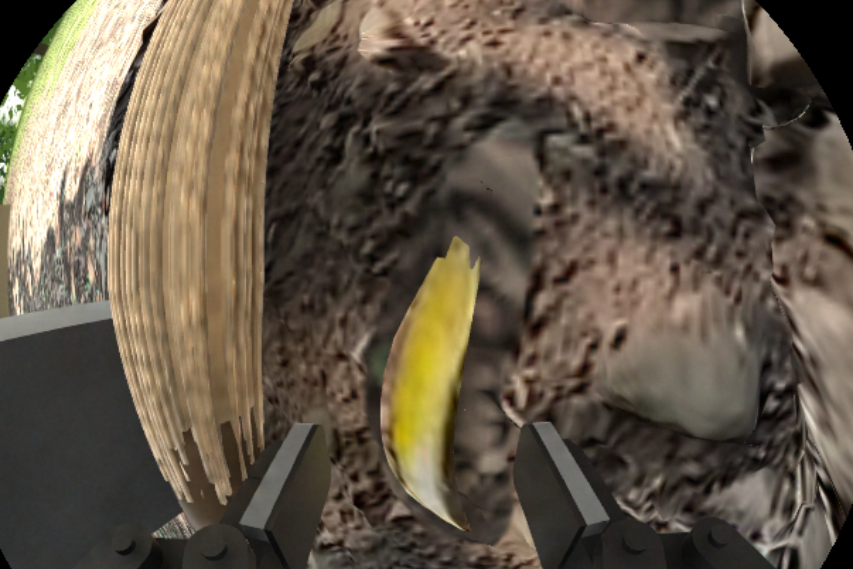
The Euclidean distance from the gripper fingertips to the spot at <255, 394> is 57 millimeters.
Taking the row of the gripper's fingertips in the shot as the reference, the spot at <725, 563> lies below it.
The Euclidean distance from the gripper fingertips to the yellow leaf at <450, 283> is 53 millimeters.
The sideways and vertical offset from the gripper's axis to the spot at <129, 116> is 89 millimeters left and 102 millimeters up.
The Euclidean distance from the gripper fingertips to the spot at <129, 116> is 136 millimeters.
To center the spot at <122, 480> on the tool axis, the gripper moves 173 millimeters left and 64 millimeters down.
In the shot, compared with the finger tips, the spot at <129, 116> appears higher.
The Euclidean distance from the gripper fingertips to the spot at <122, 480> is 186 millimeters.
